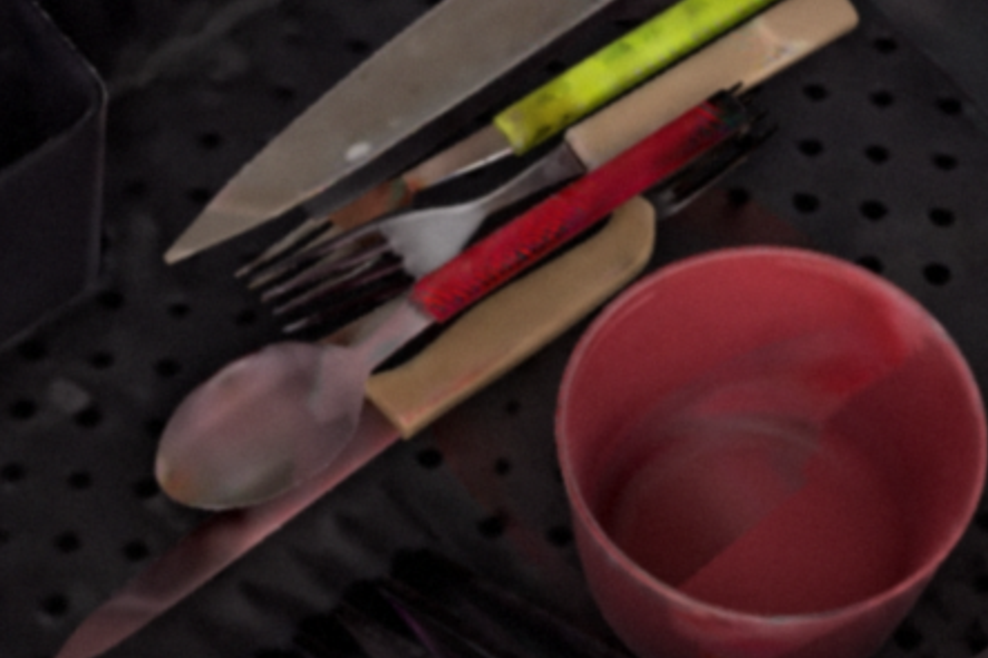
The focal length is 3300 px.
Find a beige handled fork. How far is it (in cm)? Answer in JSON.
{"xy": [424, 237], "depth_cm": 91.6}
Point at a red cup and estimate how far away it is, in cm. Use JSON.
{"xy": [850, 478], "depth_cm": 87.2}
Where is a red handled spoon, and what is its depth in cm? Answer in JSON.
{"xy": [299, 429], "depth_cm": 88.6}
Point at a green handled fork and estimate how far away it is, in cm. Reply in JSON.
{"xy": [578, 101], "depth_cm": 92.7}
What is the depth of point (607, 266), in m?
0.897
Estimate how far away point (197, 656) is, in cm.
86.5
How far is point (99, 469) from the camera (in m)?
0.892
